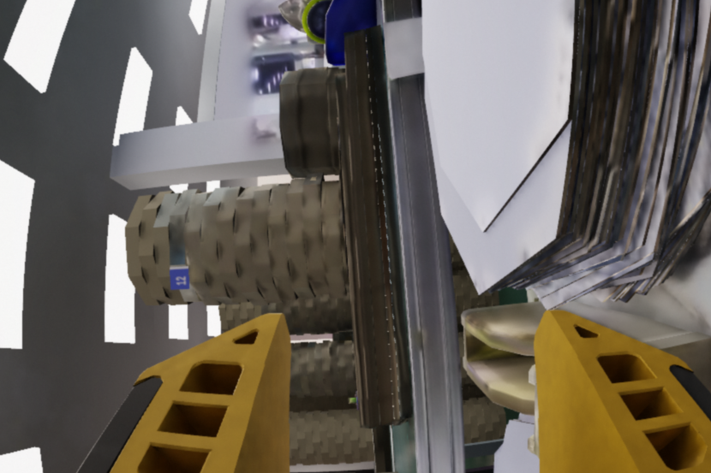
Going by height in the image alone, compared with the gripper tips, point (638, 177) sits higher.
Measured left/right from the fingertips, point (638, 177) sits 115 millimetres right.
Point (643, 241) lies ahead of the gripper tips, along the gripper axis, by 81 millimetres.
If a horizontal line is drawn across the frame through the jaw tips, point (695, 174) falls above it.
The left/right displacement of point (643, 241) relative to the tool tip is 126 millimetres right.
